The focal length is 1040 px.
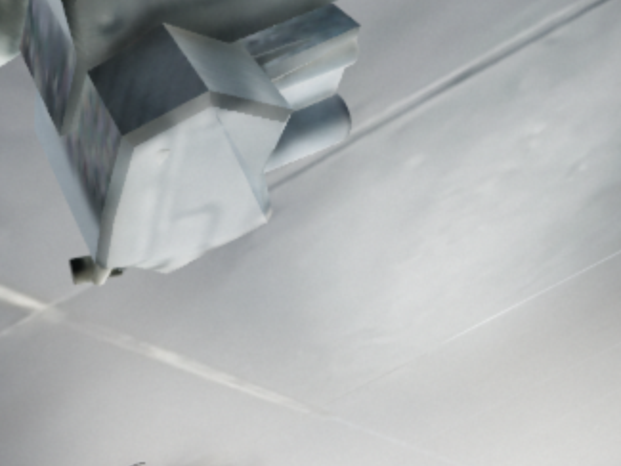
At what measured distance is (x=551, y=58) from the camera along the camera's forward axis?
1.396 feet

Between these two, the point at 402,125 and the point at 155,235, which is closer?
the point at 155,235

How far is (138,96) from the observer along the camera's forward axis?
0.587 feet

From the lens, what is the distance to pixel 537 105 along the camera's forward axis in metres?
0.463

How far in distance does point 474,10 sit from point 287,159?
0.170 m

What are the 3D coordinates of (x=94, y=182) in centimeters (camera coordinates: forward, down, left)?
(19.4, -1.0, 4.1)

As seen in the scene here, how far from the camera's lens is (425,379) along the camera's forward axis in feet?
2.894

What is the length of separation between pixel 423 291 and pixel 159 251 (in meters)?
0.447

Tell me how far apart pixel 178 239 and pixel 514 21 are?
0.711 ft

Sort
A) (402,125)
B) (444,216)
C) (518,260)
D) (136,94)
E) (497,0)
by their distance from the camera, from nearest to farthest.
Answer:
(136,94) → (497,0) → (402,125) → (444,216) → (518,260)

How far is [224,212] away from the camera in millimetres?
205

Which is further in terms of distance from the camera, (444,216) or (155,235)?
(444,216)

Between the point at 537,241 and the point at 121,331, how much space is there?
0.289 metres

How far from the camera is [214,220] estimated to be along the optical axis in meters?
0.206

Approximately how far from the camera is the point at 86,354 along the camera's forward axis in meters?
0.488

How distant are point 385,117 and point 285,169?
4.3 cm

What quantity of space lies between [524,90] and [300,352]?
0.260m

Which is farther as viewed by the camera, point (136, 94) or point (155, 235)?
point (155, 235)

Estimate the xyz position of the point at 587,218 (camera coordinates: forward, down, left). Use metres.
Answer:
(0.658, -0.009, -0.169)

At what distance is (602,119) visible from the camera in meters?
0.514

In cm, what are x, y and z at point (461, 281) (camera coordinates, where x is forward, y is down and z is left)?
(66.1, 3.0, -9.3)

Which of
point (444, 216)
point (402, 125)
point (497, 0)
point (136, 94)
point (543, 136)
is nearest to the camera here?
point (136, 94)

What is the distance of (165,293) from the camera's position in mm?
464
